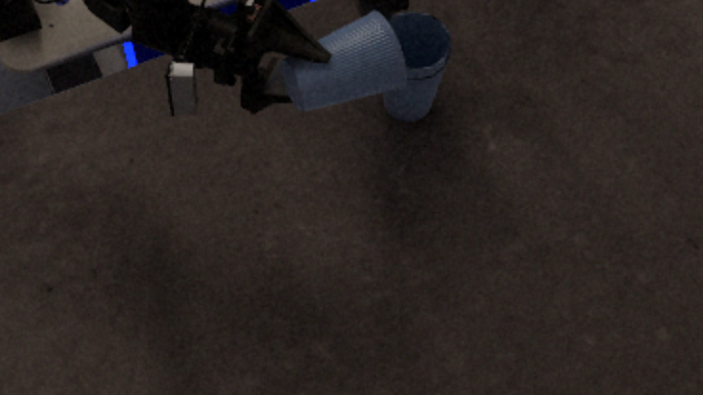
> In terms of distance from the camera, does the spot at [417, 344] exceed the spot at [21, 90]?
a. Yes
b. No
b. No
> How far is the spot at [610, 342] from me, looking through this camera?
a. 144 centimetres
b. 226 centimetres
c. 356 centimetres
a. 144 centimetres
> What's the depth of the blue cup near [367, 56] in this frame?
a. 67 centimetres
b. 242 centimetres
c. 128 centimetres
c. 128 centimetres
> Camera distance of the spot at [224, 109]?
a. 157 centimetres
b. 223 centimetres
a. 157 centimetres
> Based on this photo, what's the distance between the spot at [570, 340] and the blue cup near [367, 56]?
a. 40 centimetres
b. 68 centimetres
a. 40 centimetres
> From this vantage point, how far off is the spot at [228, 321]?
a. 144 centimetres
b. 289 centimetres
a. 144 centimetres
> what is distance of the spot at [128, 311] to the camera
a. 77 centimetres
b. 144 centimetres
b. 144 centimetres
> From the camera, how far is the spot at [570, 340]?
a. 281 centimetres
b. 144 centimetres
b. 144 centimetres
